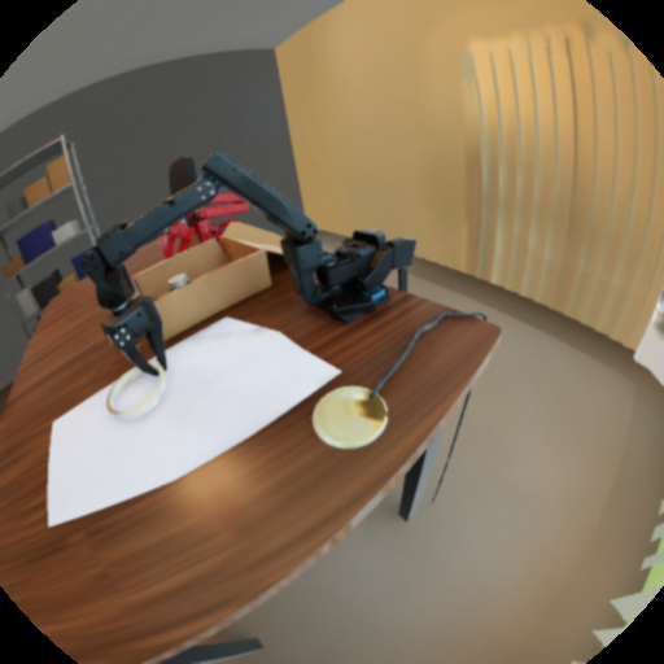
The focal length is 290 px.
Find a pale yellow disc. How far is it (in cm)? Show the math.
Location: (344, 429)
Edge pixels: (312, 417), (387, 417)
Size in the image = 387 - 312 = 75 px
Physical size: about 6.4 cm
Depth = focal length * physical size / size in the image = 290 * 6.4 / 75 = 24.7 cm
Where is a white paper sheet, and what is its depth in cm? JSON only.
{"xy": [228, 402], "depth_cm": 27.3}
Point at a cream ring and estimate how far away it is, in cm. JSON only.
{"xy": [122, 416], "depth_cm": 25.5}
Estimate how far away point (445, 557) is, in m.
0.629
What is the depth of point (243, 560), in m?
0.148
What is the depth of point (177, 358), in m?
0.346
